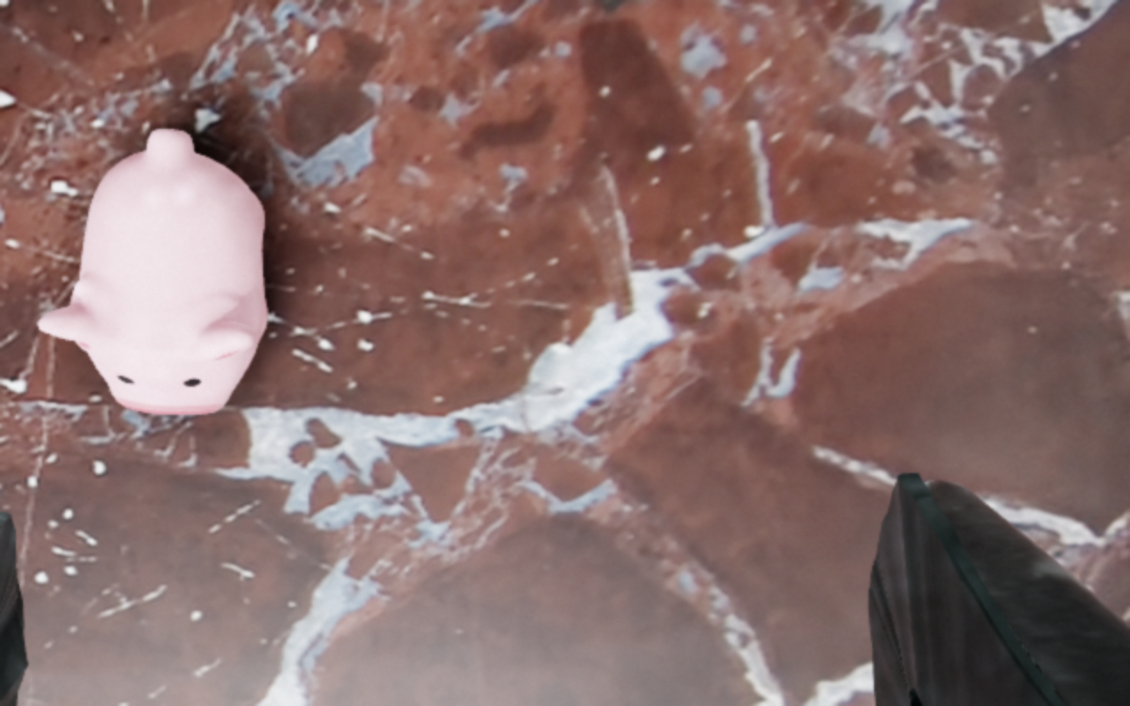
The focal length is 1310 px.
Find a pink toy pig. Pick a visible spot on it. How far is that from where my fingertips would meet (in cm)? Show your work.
Where the fingertips would meet: pixel (455, 561), depth ≈ 9.1 cm
Pink toy pig: pixel (135, 304), depth ≈ 21.9 cm
Ahead = object depth − fingertip depth = 21.9 − 9.1 = 12.8 cm
Right of the fingertips ≈ -6.4 cm
Down from the fingertips ≈ -2.2 cm
Total distance = √(ahead² + right² + down²) = √(12.8² + (-6.4)² + (-2.2)²) = 14.5 cm
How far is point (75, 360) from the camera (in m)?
0.247
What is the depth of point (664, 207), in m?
0.247
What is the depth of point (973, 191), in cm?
24.7
